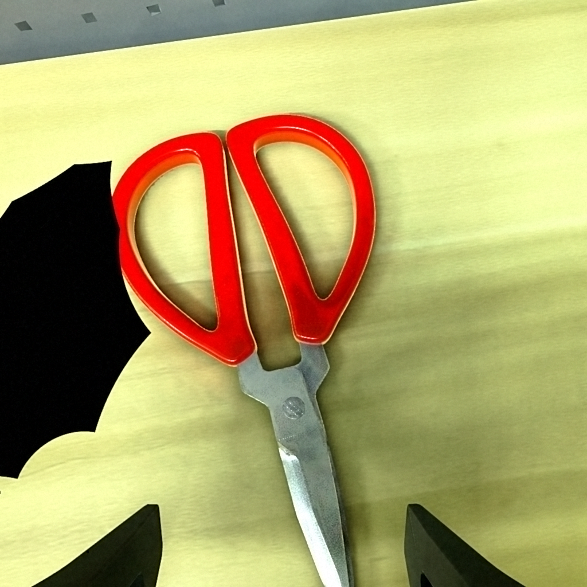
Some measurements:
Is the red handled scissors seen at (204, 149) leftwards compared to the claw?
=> Yep.
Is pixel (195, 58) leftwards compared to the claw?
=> Yep.
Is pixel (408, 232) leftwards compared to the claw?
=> Nope.
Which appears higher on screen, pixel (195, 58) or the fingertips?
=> Pixel (195, 58).
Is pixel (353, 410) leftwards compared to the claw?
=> Nope.
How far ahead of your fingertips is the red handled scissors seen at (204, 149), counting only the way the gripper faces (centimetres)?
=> Approximately 7.8 cm.
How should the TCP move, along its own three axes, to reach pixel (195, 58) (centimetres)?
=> Left 3.5 cm, then up 11.9 cm, then forward 10.9 cm.
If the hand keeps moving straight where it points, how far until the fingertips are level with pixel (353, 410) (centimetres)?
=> Approximately 4.4 cm.
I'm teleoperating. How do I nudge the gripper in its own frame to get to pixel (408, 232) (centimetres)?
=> Right 4.2 cm, then up 5.8 cm, then forward 7.4 cm.
